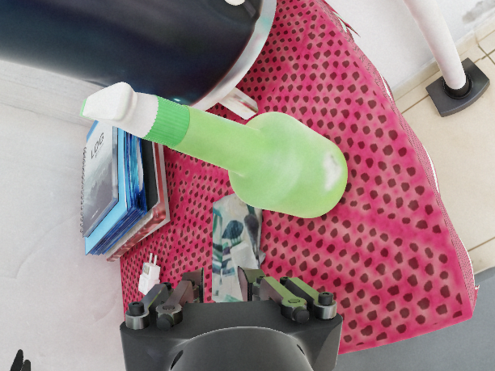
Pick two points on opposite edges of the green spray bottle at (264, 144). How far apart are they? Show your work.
Physical span ≈ 7.9 cm
Endpoints: (244, 202), (276, 111)
Apparent span = √((276 - 244)² + (202 - 111)²) = 96 px
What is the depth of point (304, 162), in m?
0.216
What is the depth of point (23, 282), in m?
0.540
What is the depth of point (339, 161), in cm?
25.0
